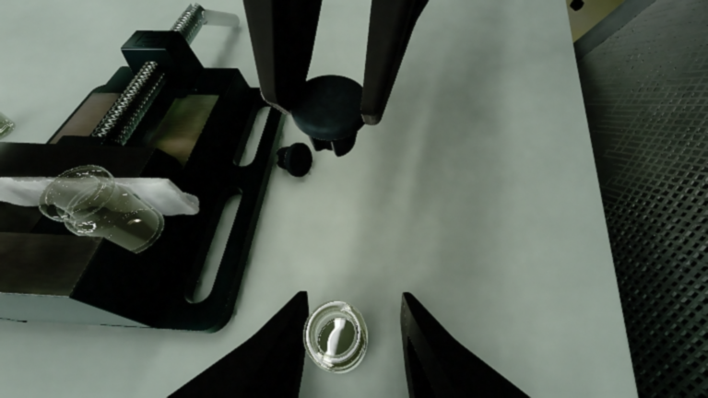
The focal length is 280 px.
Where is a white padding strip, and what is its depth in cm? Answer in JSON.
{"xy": [171, 199], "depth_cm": 10.8}
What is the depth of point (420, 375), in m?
0.087
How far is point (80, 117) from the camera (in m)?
0.152
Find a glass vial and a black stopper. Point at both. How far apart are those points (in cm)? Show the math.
Glass vial: at (333, 324), depth ≈ 11.6 cm
Black stopper: at (330, 95), depth ≈ 6.6 cm
Difference in the image plane ≈ 7.6 cm
Depth difference = 11.6 - 6.6 = 5.0 cm
Straight-line distance = √(difference in the image plane² + depth difference²) = √(7.6² + 5.0²) = 9.1 cm
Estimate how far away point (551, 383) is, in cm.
10.6
